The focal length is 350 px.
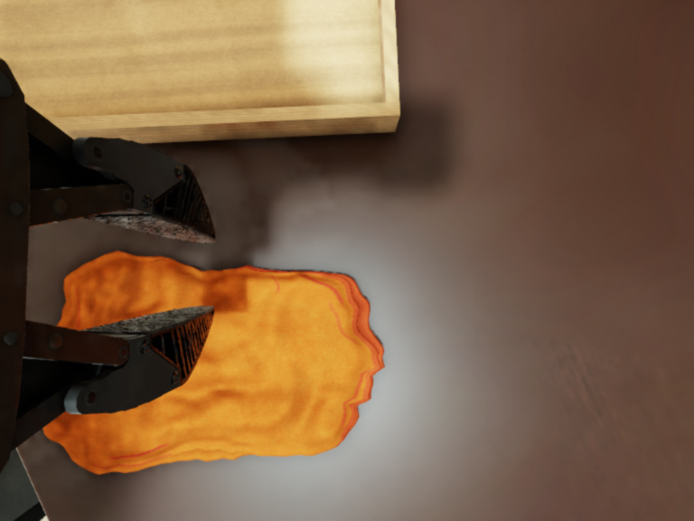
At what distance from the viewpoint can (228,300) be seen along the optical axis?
223 mm

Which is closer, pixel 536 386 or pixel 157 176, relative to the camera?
pixel 157 176

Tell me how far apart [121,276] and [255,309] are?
0.09 m

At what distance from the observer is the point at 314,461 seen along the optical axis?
224mm

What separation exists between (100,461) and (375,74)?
301 millimetres

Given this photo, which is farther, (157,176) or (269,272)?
(269,272)

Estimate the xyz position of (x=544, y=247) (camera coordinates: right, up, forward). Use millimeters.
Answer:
(129, 9, 229)

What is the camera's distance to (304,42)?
0.745 feet

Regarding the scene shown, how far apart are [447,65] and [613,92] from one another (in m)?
0.11

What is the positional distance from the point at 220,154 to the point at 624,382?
302 mm

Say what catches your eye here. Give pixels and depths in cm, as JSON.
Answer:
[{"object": "wooden tray wall", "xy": [352, 123], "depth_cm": 21.6}]

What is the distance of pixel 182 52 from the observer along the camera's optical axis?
0.23m

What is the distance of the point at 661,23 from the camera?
0.23m

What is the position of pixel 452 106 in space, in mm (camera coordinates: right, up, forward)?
(70, 103, 233)

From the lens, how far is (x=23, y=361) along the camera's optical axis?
8.8 centimetres

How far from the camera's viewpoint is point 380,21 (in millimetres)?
216

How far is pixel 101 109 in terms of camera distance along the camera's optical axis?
0.23 m
